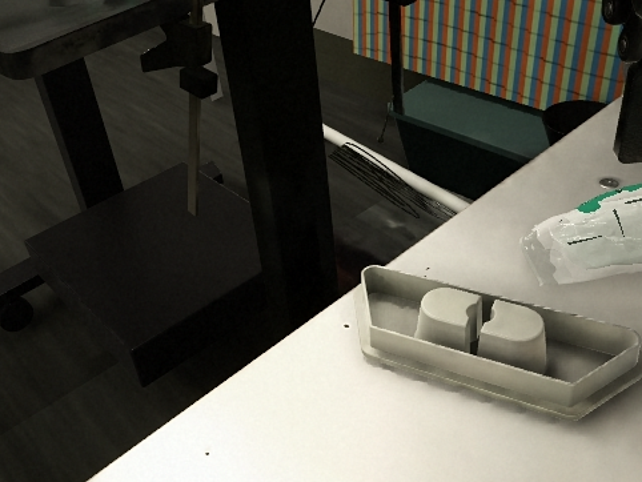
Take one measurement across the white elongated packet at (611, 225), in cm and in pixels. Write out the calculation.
Physical size ≈ 3.0 cm
Edge pixels: (607, 192), (618, 274)
Apparent size = √((618 - 607)² + (274 - 192)²) = 83 px
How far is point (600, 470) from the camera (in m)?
0.20
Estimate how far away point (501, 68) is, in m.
1.61
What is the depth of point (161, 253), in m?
1.38
